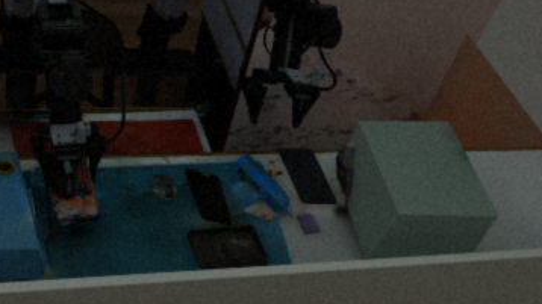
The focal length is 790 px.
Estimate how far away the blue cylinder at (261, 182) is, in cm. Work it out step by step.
Actual size: about 16.1 cm
Endpoints: (239, 157), (293, 217)
Apparent size = sqrt((293 - 239)^2 + (217 - 157)^2) = 81 px
Depth = focal length * actual size / apparent size = 790 * 16.1 / 81 = 157.0 cm
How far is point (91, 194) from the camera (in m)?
1.353
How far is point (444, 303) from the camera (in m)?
1.218
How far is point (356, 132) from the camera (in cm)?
150.3
